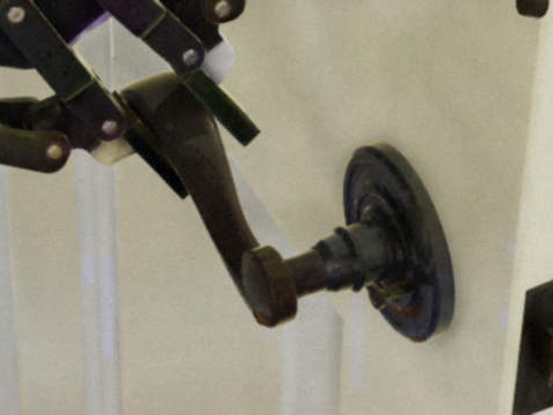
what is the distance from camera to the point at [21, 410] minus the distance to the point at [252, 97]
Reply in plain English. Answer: The point at [21, 410] is farther by 48.1 centimeters.
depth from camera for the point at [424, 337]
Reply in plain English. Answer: Depth: 85.0 centimeters.
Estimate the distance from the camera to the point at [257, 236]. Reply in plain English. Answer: Roughly 101.1 centimeters.
